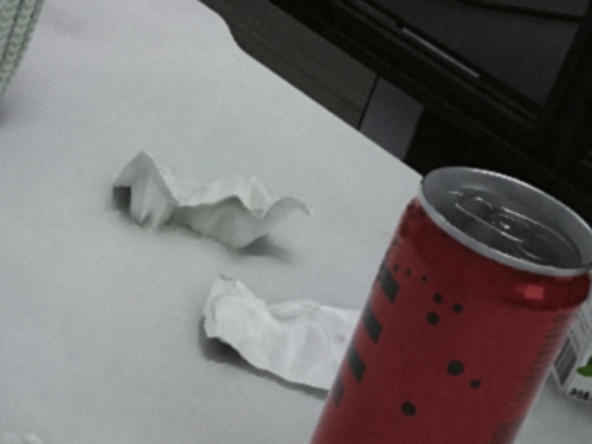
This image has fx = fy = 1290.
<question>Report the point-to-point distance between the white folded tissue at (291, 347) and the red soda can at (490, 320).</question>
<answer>19.2 centimetres.</answer>
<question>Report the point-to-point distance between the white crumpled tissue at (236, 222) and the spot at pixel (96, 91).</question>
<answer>15.3 centimetres.</answer>
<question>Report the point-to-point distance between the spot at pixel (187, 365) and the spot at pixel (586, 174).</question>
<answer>44.4 centimetres.</answer>
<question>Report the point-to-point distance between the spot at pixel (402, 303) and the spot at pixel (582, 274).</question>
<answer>4.9 centimetres.</answer>
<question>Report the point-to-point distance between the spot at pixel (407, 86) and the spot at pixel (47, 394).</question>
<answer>55.9 centimetres.</answer>
